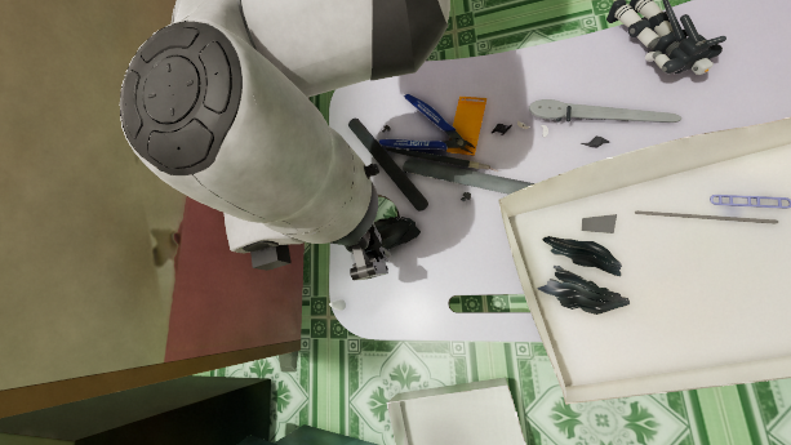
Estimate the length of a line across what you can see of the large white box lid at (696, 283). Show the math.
Real size ≈ 22.1 cm
Endpoints: (667, 141), (718, 386)
Size in the image = √((718 − 667)² + (386 − 141)²) = 250 px
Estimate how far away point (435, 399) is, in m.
0.68
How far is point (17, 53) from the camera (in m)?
0.35
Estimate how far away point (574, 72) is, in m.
0.49
